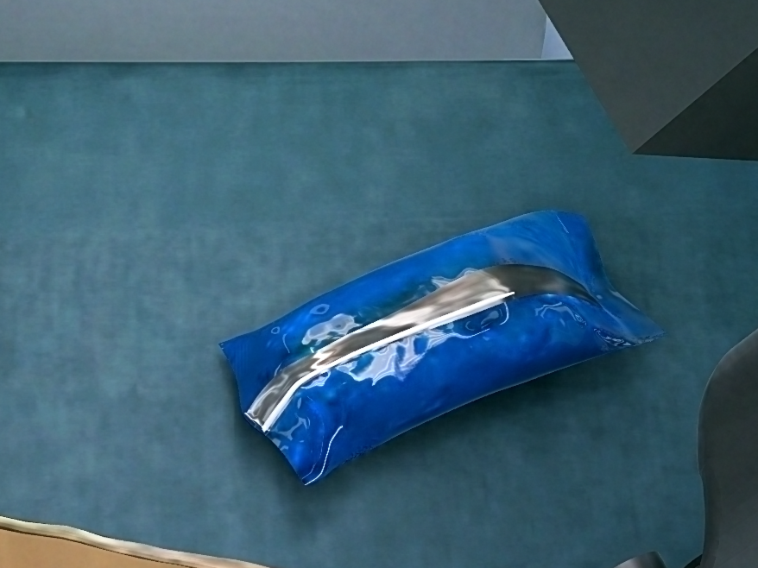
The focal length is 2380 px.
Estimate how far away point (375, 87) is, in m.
0.728
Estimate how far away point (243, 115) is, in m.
0.721
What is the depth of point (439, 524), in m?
0.645
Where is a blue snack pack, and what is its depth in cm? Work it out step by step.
Pixel: (545, 264)
Edge pixels: (406, 256), (467, 403)
Apparent span = √((467 - 406)² + (403 - 256)²) = 159 px
Real span ≈ 4.5 cm
Distance from the camera = focal length × real span / apparent span = 2380 × 4.5 / 159 = 67.4 cm
